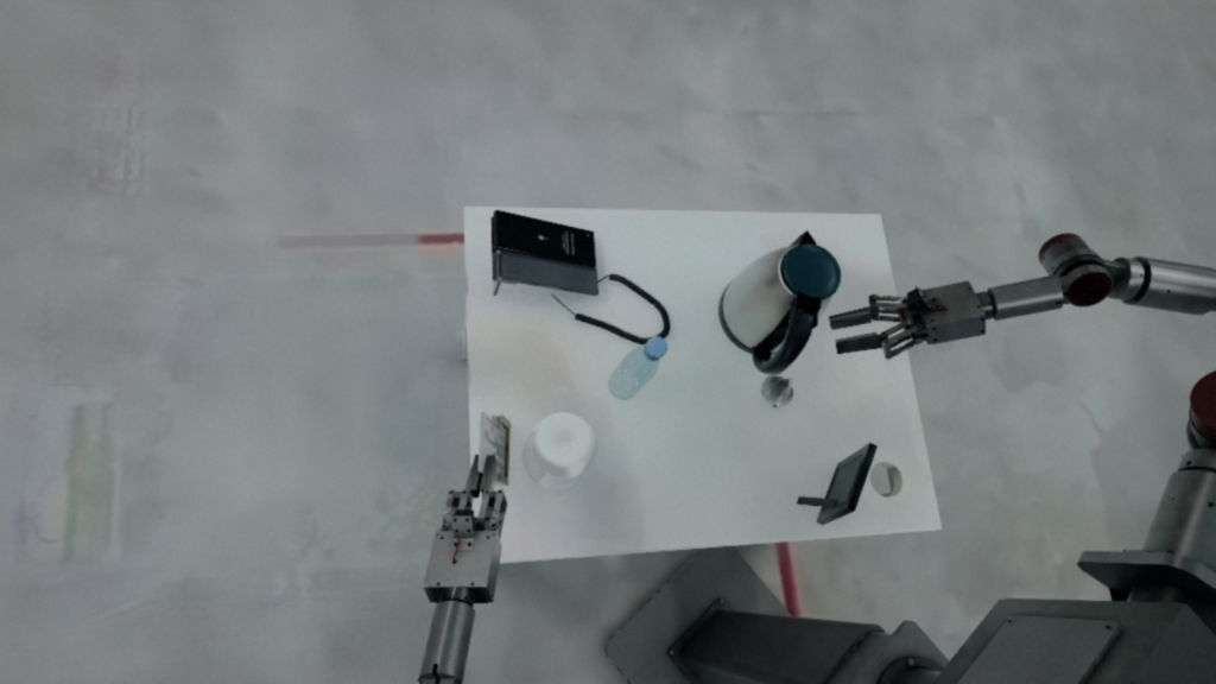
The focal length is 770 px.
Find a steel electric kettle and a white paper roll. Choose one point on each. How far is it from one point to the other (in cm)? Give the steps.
Steel electric kettle: pixel (803, 283), depth ≈ 118.6 cm
White paper roll: pixel (551, 441), depth ≈ 115.4 cm
Offset in the image plane ≈ 45.3 cm
Depth offset = 118.6 - 115.4 = 3.2 cm
Total distance = √(offset in the image plane² + depth offset²) = √(45.3² + 3.2²) = 45.4 cm
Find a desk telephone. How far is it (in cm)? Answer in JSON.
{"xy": [552, 242], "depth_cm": 129.8}
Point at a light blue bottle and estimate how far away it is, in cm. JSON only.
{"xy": [626, 375], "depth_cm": 118.3}
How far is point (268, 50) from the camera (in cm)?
221.2
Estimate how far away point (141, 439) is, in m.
1.846
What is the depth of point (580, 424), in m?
1.170
